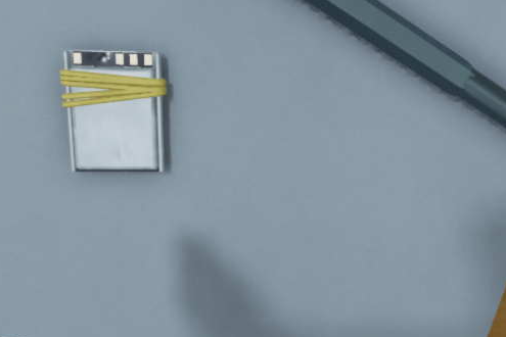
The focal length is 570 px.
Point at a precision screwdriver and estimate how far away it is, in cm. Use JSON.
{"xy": [358, 12], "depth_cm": 14.0}
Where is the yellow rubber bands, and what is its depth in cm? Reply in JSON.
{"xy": [131, 89], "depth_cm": 14.3}
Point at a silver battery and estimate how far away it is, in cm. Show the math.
Pixel: (127, 145)
Edges: (69, 136), (163, 133)
Size in the image = √((163 - 69)² + (136 - 133)²) = 94 px
Physical size ≈ 2.4 cm
Distance from the camera = focal length · physical size / size in the image = 570 · 2.4 / 94 = 14.6 cm
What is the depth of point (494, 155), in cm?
16.3
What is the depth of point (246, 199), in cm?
15.9
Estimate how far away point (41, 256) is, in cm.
15.7
